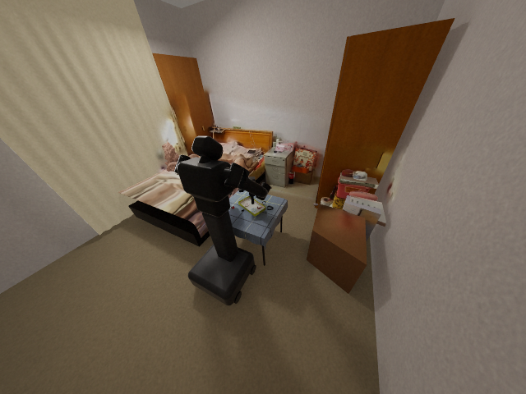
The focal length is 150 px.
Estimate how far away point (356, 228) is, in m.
1.404
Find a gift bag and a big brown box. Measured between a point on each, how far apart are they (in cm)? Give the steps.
Gift bag: pixel (306, 156), depth ≈ 272.4 cm
Big brown box: pixel (342, 257), depth ≈ 128.0 cm
Offset in the image plane ≈ 121.9 cm
Depth offset = 272.4 - 128.0 = 144.4 cm
Straight-line distance = sqrt(offset in the image plane^2 + depth offset^2) = sqrt(121.9^2 + 144.4^2) = 189.0 cm
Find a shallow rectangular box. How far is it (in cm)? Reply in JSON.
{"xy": [249, 199], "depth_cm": 179.3}
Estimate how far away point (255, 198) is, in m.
1.801
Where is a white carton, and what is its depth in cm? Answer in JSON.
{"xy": [376, 203], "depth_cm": 147.1}
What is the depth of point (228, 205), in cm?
115.4
